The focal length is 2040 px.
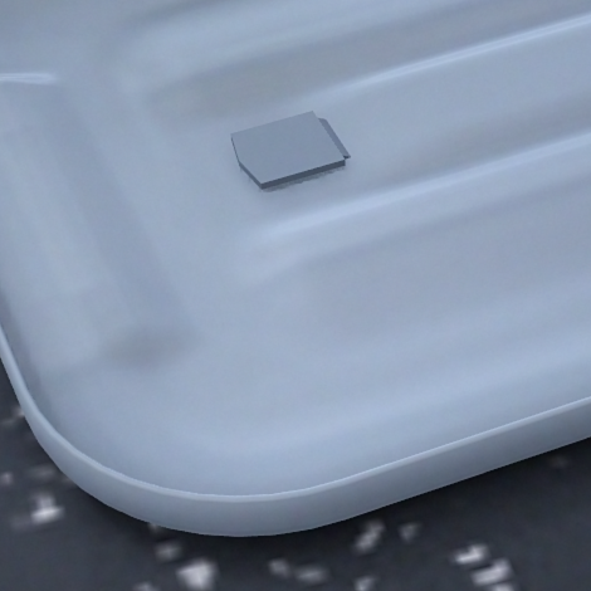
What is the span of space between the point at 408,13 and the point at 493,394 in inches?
4.77

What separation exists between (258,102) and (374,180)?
0.037 meters

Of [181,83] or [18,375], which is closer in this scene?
[18,375]

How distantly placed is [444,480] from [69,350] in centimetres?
7.7

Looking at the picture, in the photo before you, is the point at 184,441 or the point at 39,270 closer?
the point at 184,441

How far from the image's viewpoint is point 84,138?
42.9cm

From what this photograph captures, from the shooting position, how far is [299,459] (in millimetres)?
355

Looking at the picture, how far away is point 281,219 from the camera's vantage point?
1.342 ft

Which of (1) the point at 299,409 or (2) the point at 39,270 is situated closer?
(1) the point at 299,409

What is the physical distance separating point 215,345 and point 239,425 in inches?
0.88

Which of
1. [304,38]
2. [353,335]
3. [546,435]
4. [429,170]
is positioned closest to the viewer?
[546,435]

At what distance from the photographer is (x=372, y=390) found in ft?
1.219

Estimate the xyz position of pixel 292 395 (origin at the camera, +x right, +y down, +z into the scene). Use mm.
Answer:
(-1, 18, 372)

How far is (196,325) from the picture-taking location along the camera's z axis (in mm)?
387

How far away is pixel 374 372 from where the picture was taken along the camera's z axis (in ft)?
1.232

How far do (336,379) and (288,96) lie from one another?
8.7 cm

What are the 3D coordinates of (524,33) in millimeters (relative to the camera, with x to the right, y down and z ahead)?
(51, -58, 451)

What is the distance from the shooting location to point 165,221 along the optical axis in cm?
41.1

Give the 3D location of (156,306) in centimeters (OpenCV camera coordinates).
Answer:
(-2.6, 0.2, 38.8)

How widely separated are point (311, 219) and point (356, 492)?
8.3cm

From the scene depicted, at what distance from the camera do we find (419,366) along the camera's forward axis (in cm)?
37.6

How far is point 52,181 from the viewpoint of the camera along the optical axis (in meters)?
0.412

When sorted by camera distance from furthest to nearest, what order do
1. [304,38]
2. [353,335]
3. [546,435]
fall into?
[304,38]
[353,335]
[546,435]
